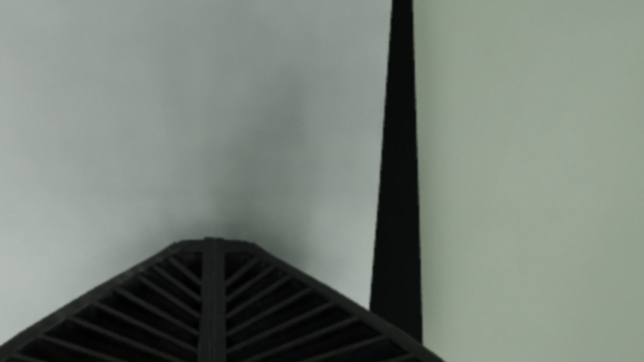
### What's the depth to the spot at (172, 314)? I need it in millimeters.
approx. 118 mm

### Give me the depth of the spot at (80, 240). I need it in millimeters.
approx. 140 mm

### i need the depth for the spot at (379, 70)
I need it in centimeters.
approx. 12.8 cm

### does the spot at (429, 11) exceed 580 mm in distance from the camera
no

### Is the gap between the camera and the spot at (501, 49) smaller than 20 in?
yes

